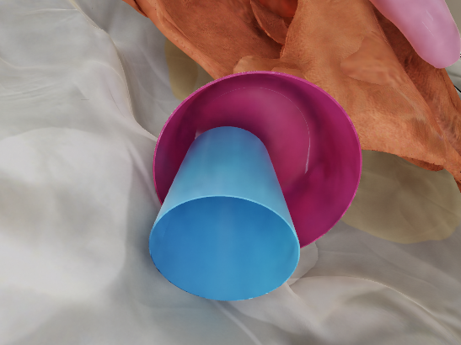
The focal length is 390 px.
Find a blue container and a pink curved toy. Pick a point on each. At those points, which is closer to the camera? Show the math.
Blue container: pixel (227, 254), depth ≈ 24.3 cm
Pink curved toy: pixel (405, 6), depth ≈ 33.1 cm
Compare the depths: 24.3 < 33.1
Answer: blue container
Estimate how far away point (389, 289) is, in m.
0.308
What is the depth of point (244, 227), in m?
0.255
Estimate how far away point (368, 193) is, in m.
0.470
